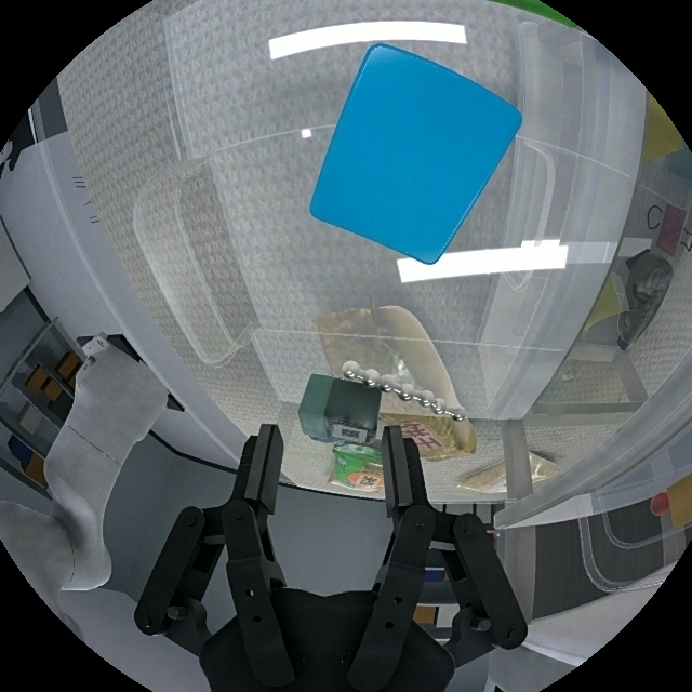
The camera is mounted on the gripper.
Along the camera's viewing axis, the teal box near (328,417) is 11 cm out.
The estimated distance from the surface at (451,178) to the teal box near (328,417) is 10 cm.
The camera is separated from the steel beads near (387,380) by 12 cm.
